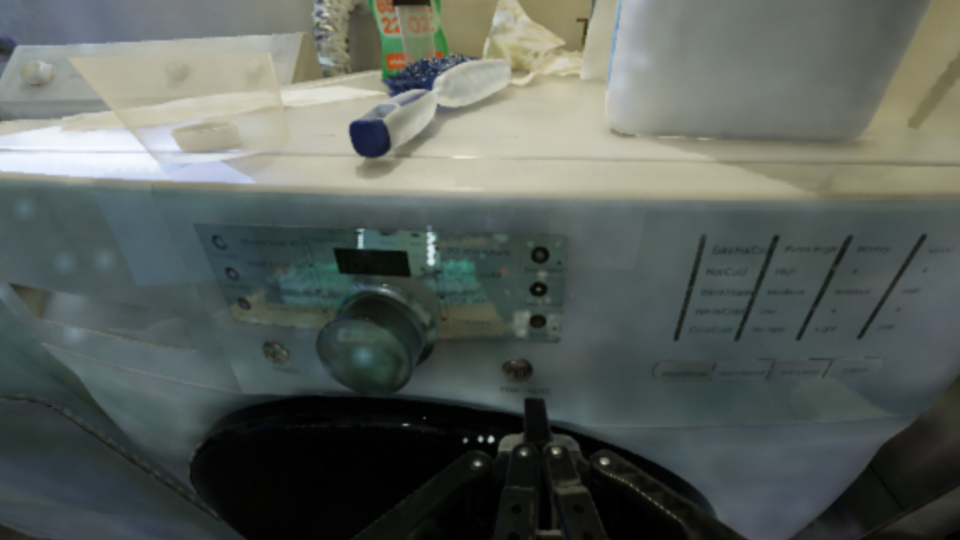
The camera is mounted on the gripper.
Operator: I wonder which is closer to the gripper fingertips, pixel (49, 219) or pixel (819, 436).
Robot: It's pixel (819, 436).
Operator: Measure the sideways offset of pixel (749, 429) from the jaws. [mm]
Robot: Maybe 140 mm right.
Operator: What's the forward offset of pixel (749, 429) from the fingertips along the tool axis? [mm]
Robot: Still 25 mm.
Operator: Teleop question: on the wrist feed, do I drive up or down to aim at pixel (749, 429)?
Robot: I'd say down.
